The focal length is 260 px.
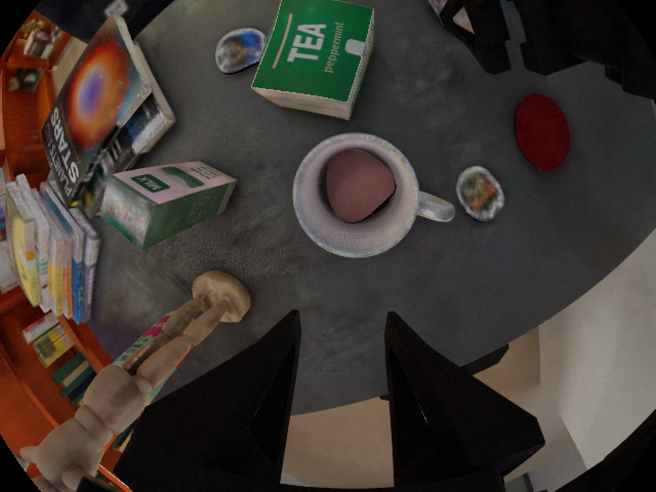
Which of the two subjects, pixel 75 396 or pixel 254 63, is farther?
pixel 75 396

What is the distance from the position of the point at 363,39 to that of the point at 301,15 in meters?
0.05

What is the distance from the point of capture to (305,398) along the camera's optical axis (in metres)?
0.34

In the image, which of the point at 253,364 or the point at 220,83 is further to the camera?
the point at 220,83

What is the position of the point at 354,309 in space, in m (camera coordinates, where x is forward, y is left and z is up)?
(0.283, -0.029, -0.070)

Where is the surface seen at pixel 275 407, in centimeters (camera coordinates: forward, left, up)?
(8.2, 1.9, -5.9)

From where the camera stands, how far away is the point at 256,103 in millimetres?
226

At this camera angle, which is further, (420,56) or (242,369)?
(420,56)

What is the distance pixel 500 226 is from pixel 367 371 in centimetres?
24.0

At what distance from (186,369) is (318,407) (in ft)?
0.76

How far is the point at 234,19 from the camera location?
195 mm

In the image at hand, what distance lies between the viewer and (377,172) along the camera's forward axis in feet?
0.67

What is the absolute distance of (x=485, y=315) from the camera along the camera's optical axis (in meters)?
0.27

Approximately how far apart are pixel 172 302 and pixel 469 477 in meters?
0.38

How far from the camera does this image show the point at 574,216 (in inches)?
8.42

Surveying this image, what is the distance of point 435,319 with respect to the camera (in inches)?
10.87

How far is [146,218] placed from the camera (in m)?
0.14
